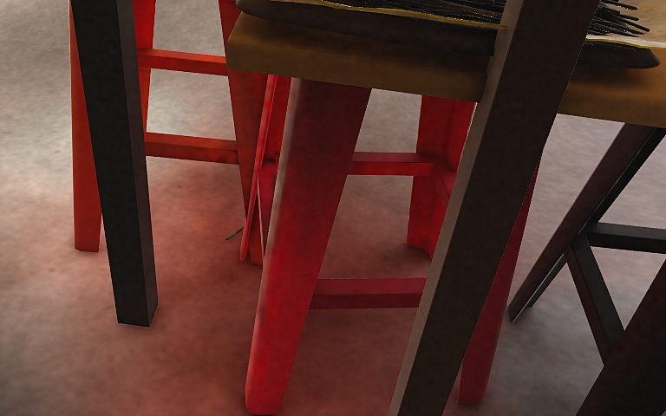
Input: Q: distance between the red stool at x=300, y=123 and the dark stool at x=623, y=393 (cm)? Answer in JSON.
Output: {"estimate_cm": 41.4}
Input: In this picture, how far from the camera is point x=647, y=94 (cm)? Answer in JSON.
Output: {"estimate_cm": 41.6}
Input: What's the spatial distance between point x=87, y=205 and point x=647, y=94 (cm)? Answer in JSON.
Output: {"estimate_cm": 73.9}
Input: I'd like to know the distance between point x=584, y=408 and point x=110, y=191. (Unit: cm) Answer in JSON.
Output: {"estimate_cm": 56.9}
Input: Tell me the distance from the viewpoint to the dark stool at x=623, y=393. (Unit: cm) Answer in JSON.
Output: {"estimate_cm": 64.4}
